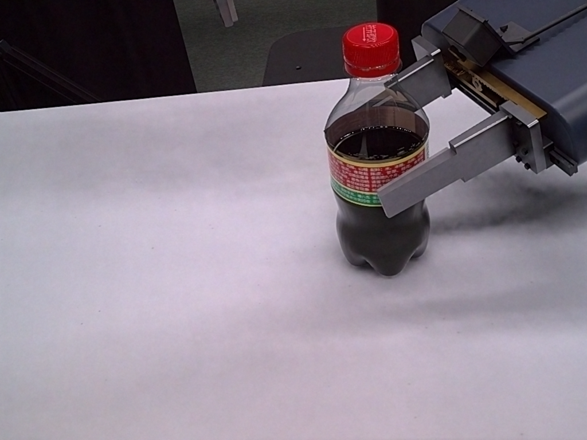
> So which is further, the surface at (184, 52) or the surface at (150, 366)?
surface at (184, 52)
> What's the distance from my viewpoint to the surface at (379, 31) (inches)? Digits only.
14.1
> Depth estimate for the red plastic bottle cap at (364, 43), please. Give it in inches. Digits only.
13.8
